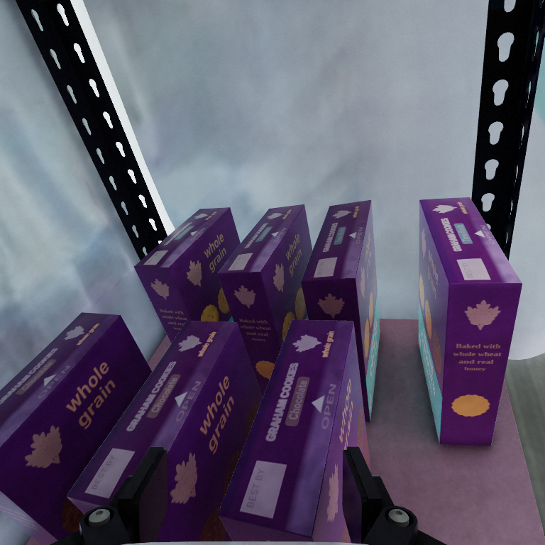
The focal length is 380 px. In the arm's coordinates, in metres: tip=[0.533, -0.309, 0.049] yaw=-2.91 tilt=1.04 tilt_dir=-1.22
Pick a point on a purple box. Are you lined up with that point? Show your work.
Purple box: pixel (453, 328)
Where the gripper would land, going straight down: (258, 470)
Gap right in the image ≈ 0.137 m
Gap up in the image ≈ 0.110 m
Image right, in the arm's axes = (cos(yaw), sin(yaw)) = (cos(-2.91), sin(-2.91)) = (-0.973, -0.230)
Image up, in the arm's axes = (-sin(yaw), cos(yaw)) = (0.230, -0.973)
Move = gap right × image right + gap up × image up = 0.137 × (-0.973, -0.230) + 0.110 × (0.230, -0.973) = (-0.108, -0.139) m
Goal = tip + move = (0.533, -0.309) + (-0.108, -0.139) = (0.425, -0.448) m
Length of the move = √((-0.108)² + (-0.139)²) = 0.176 m
Lined up (within 0.02 m)? 0.176 ≥ 0.02, so no
